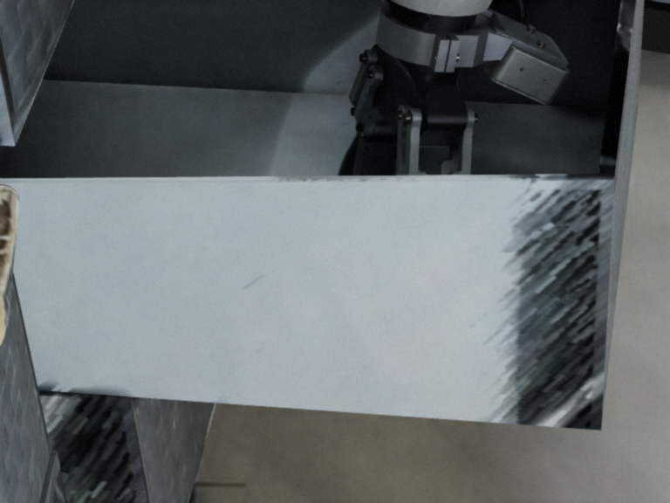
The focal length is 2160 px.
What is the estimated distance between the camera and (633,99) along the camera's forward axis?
1276 millimetres

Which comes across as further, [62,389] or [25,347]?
[62,389]

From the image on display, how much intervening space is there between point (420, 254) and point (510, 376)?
0.099 metres

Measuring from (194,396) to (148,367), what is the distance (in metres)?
0.032

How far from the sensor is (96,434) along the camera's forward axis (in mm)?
1250

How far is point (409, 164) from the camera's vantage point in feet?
3.828

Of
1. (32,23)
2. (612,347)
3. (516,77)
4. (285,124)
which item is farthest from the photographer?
(612,347)

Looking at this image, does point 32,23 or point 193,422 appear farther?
point 193,422

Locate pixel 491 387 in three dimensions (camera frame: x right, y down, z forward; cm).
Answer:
(8.5, 7.4, 117.6)

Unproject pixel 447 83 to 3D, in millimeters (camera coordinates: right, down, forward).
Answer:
(61, -91, 1172)

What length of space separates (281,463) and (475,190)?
0.423 meters

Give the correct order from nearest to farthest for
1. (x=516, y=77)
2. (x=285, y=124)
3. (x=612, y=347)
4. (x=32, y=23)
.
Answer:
(x=32, y=23), (x=516, y=77), (x=285, y=124), (x=612, y=347)

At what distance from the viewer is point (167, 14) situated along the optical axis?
4.514ft

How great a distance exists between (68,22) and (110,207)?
0.302 m

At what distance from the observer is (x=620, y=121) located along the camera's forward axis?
1.093m

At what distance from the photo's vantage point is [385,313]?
114.8cm

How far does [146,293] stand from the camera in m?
1.163

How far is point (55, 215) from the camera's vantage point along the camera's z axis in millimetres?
1132

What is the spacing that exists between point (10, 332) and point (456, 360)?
0.241 meters

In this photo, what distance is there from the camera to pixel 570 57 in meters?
1.354

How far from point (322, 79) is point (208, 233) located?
29.4 cm

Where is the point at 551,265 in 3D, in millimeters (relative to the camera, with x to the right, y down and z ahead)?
(111, 7, 1106)

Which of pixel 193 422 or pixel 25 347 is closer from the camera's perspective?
pixel 25 347
